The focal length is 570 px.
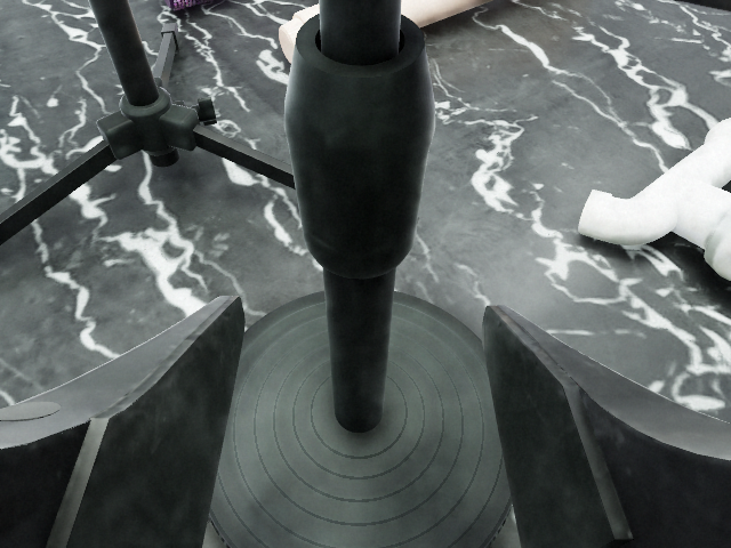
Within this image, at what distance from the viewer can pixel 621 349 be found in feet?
0.74

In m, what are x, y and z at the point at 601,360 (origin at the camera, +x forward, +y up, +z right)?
(0.223, -0.034, 0.092)

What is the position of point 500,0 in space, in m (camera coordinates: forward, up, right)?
(0.387, 0.185, 0.091)

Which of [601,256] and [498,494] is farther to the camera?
[601,256]

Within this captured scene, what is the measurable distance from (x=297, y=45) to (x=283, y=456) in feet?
0.45

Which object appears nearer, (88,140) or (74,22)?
(88,140)

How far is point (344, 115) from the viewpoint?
0.265ft

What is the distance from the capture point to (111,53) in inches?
8.84

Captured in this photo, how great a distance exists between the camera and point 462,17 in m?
0.37

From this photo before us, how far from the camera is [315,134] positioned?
0.08 m

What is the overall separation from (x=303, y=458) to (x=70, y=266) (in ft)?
0.47

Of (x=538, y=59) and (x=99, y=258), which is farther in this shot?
(x=538, y=59)

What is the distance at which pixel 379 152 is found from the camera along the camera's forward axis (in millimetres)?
84

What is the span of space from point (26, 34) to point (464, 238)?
1.007 feet

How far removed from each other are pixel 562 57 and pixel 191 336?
314 mm

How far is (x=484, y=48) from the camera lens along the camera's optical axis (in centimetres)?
35.3

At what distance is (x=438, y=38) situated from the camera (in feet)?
1.18
